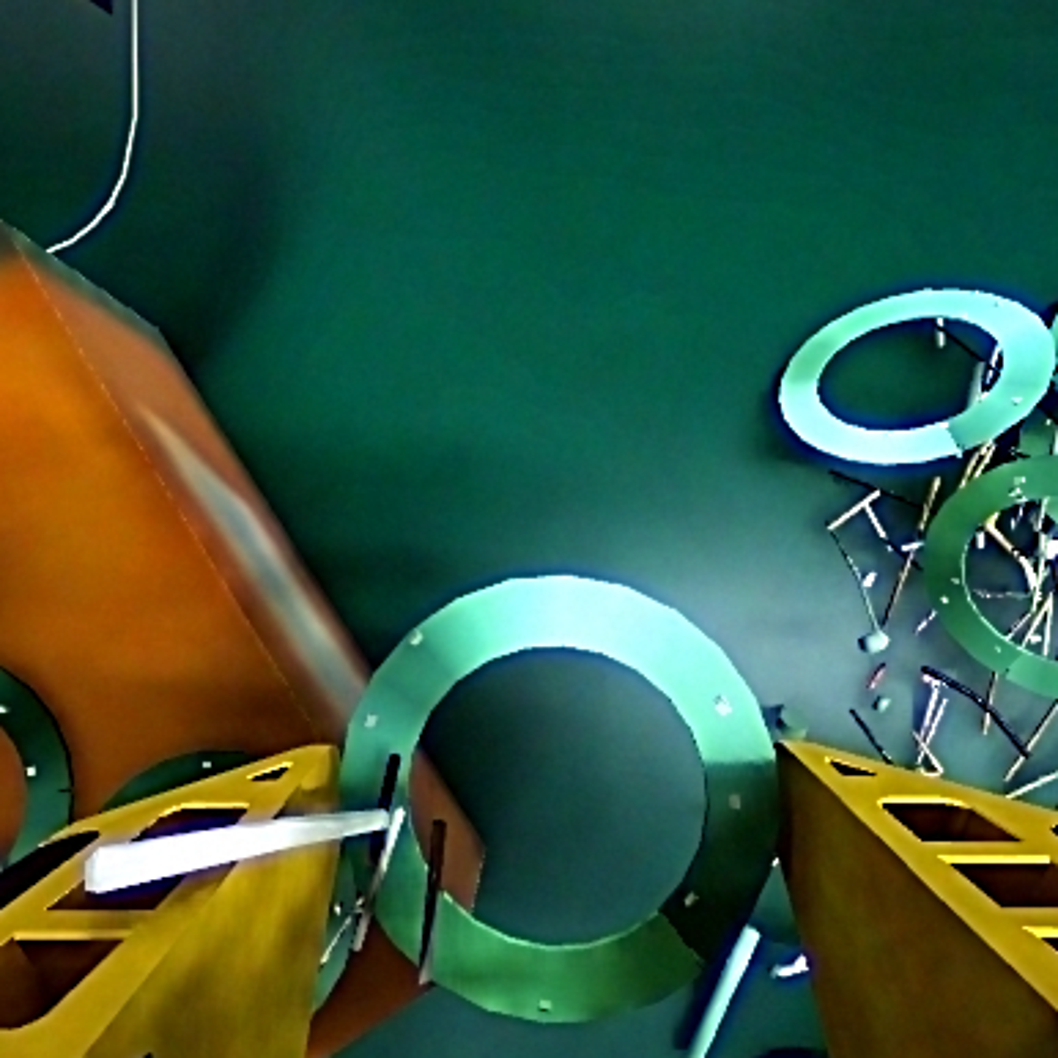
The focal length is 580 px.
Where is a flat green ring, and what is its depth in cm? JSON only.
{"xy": [659, 955], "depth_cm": 8.7}
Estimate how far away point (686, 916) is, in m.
0.09
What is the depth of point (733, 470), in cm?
19.9
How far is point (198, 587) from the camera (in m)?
0.14
